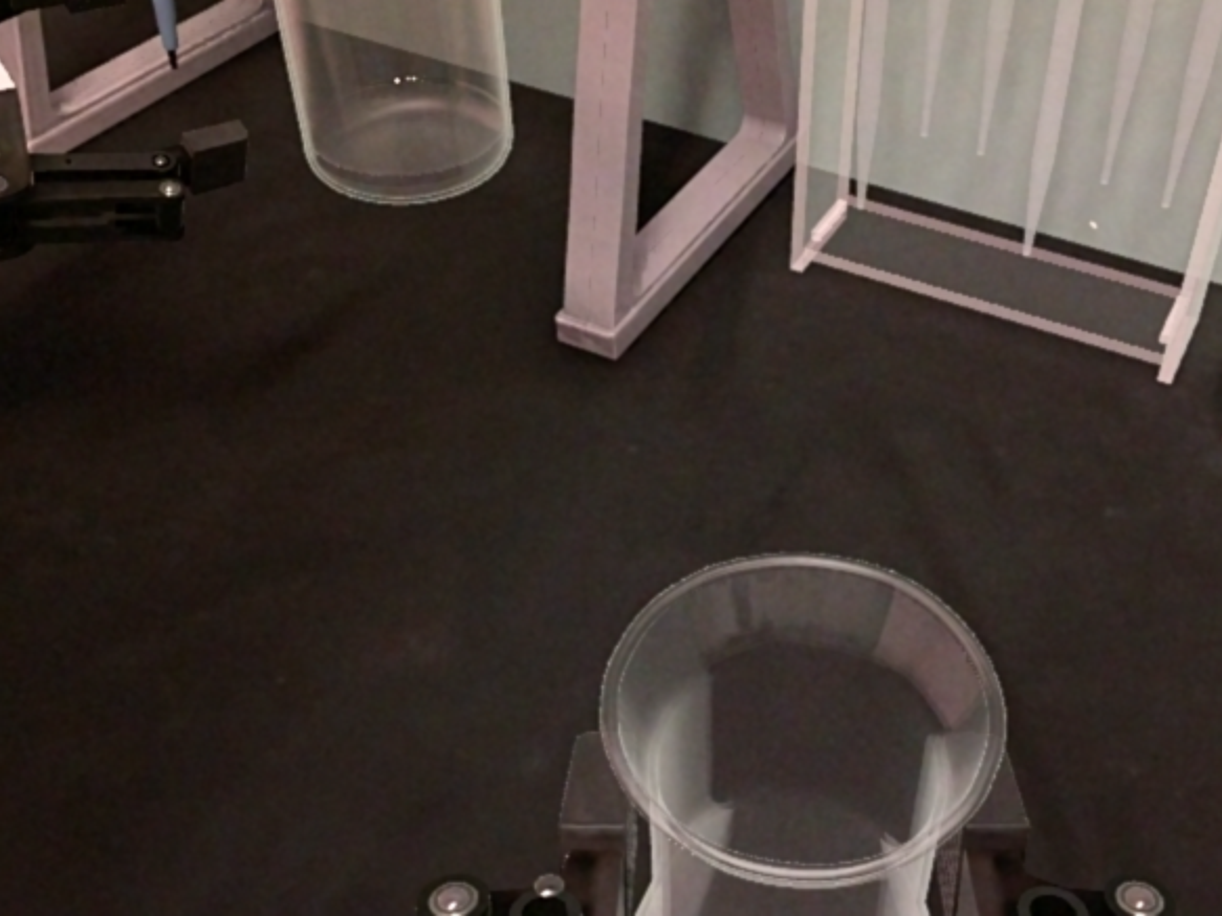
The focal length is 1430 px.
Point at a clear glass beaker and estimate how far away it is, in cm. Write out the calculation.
Location: (397, 9)
Edge pixels: (287, 61), (502, 40)
Apparent size = √((502 − 287)² + (61 − 40)²) = 216 px
True size ≈ 8.5 cm
Depth = focal length × true size / apparent size = 1430 × 8.5 / 216 = 56.3 cm
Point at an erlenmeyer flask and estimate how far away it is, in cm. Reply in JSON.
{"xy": [843, 713], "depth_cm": 18.7}
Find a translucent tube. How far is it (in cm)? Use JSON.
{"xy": [1197, 76], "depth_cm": 46.6}
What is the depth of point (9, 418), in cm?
48.9
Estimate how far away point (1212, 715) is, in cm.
41.2
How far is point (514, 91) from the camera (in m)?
0.677
